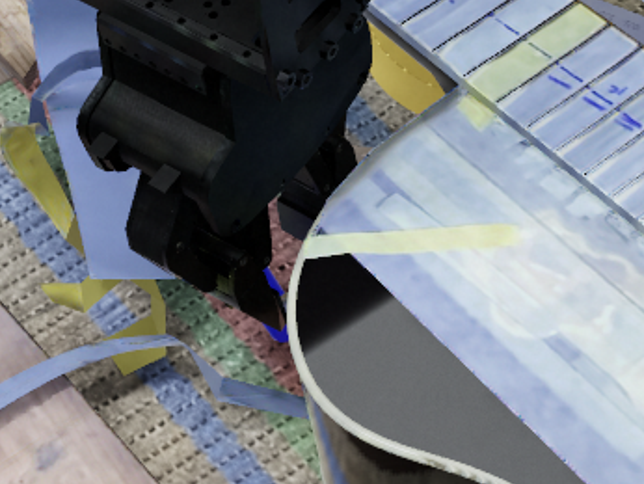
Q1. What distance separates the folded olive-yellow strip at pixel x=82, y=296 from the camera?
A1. 64.7 centimeters

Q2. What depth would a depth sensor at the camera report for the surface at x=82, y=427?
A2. 63.6 centimeters

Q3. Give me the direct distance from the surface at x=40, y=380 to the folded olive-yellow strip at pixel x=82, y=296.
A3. 3.4 centimeters

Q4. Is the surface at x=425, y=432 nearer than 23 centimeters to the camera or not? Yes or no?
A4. No

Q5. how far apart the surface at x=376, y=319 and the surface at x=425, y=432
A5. 4.5 centimeters

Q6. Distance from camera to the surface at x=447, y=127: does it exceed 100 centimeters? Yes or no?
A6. No

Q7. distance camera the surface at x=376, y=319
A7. 56.1 centimeters

